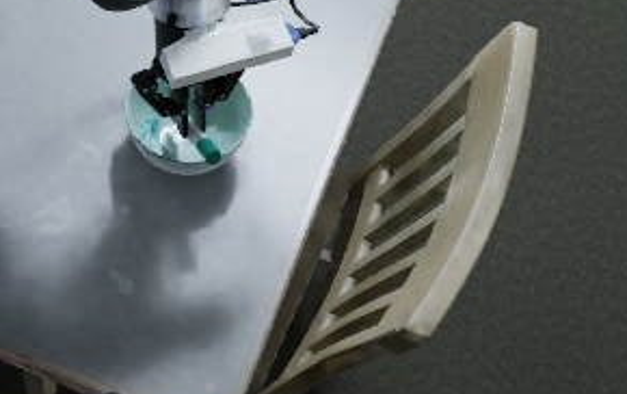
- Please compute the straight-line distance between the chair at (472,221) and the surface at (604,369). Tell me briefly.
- ~1.04 m
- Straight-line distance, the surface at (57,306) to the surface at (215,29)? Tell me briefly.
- ~0.37 m
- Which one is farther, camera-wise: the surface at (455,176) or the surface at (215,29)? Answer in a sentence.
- The surface at (455,176) is deeper.
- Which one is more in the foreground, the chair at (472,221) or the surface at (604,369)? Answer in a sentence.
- The chair at (472,221) is closer.
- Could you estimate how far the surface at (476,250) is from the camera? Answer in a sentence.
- I'd say 1.27 m.
